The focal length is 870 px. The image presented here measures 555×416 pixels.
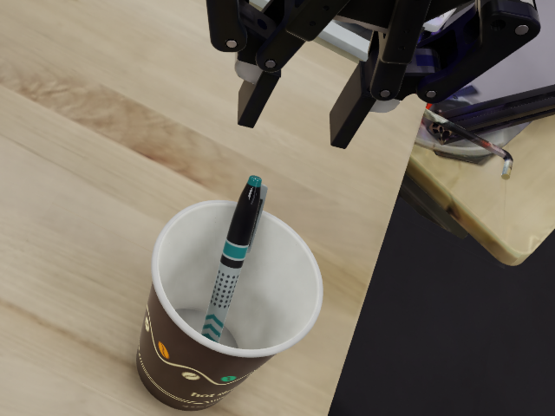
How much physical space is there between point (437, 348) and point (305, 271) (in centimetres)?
129.5

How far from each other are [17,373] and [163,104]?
231 mm

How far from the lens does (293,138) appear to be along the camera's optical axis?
0.651 metres

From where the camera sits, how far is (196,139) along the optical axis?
2.029 ft

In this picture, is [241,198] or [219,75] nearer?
[241,198]

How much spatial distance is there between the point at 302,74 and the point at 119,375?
0.304 meters

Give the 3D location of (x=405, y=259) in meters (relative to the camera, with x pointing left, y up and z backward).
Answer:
(-0.265, -0.107, -1.798)

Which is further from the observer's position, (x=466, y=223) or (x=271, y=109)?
(x=466, y=223)

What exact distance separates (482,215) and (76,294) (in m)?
0.479

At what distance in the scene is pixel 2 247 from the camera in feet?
1.700

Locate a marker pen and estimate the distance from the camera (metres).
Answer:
(225, 282), 0.460 metres

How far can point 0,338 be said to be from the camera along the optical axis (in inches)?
19.12

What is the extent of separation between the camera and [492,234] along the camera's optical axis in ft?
2.823

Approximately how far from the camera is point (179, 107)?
630 mm

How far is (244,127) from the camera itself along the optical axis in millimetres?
641

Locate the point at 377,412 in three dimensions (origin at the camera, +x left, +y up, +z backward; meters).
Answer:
(-0.181, -0.370, -1.567)

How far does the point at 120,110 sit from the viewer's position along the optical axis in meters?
0.610

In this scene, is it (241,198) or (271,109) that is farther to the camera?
(271,109)
